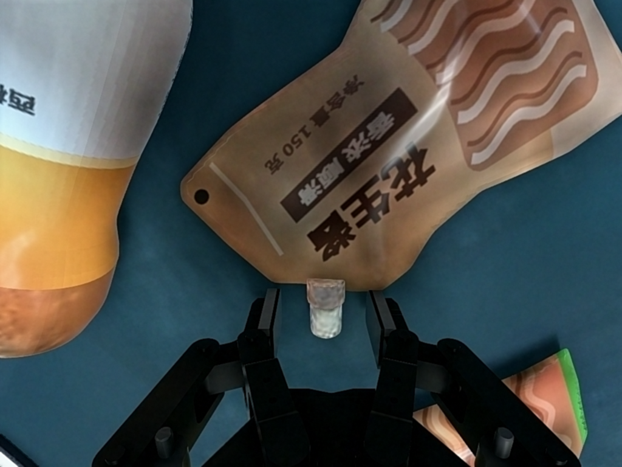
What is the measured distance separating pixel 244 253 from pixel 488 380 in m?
0.12

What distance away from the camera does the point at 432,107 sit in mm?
135

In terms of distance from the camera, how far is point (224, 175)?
0.552 ft

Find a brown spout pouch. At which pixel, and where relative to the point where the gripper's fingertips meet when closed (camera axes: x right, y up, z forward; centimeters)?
(271, 185), offset (-2.5, 6.1, -2.7)

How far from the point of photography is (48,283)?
0.449 ft

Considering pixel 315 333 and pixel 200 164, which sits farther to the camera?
pixel 315 333

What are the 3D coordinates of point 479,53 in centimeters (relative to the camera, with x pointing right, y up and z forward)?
(5.8, 6.2, 12.6)

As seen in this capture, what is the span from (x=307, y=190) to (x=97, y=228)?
87mm

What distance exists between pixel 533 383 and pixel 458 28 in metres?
0.19

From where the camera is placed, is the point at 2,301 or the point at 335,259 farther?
the point at 335,259

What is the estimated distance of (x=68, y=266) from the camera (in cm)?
14.1

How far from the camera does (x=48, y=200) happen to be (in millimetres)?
125

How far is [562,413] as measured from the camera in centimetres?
20.4

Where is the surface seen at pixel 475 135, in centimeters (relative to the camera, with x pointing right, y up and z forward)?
(6.4, 3.8, 14.3)

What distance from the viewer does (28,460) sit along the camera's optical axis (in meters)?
0.25

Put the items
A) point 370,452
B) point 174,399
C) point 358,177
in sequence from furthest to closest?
point 358,177
point 174,399
point 370,452

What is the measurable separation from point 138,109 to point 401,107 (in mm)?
94

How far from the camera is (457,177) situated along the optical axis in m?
0.16
